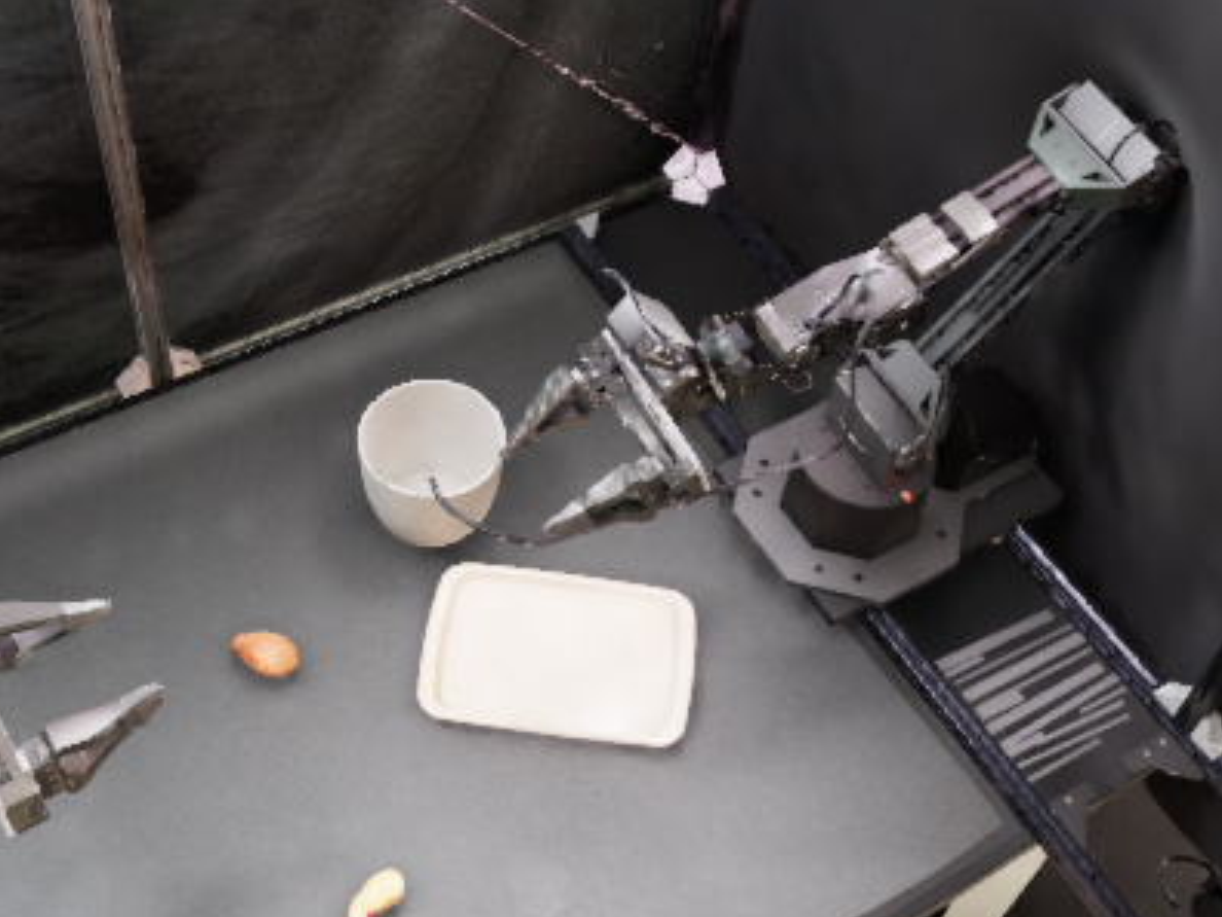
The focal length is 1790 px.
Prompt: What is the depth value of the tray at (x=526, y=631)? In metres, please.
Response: 1.52 m.

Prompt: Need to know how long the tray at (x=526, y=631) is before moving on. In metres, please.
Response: 0.23 m.

